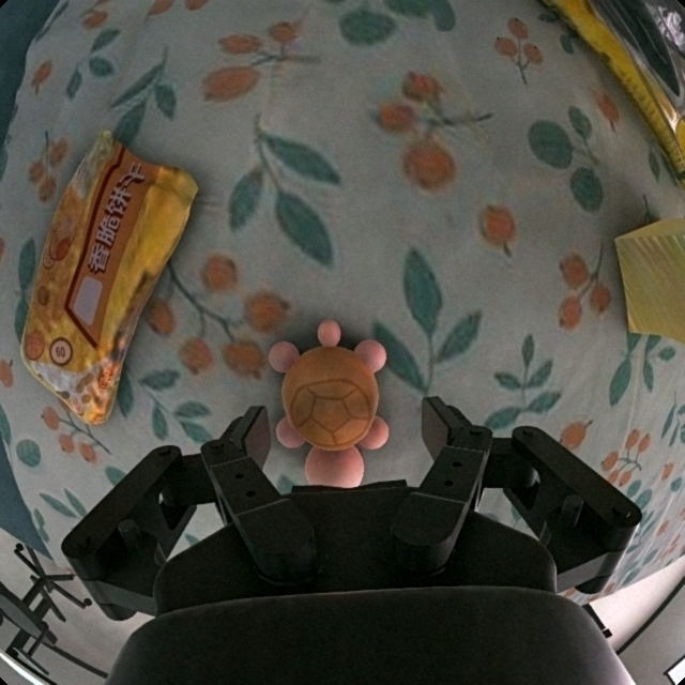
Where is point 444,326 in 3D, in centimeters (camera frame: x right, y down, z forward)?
(5.3, -0.8, 16.6)

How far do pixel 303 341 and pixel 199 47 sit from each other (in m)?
0.192

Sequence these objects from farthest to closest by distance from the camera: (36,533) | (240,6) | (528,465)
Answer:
(36,533)
(240,6)
(528,465)

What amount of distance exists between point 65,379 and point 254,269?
13.3cm

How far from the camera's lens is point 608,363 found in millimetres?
174

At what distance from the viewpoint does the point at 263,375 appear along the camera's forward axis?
0.554 ft

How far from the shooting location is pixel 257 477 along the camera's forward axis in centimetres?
7.6

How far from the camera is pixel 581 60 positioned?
0.129 meters

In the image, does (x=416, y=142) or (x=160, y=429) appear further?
(x=160, y=429)

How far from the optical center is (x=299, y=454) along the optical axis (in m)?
0.177

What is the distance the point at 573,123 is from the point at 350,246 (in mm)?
172

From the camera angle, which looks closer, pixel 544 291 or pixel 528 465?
pixel 528 465

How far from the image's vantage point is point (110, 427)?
17.3 centimetres

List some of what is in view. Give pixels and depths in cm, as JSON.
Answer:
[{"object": "yellow snack packet", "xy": [107, 260], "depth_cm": 13.7}]

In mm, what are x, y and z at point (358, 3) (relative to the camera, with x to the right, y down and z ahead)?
(9, -206, 124)

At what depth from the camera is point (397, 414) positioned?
17.5 cm

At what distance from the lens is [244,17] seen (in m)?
0.124

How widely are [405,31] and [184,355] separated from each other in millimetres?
228
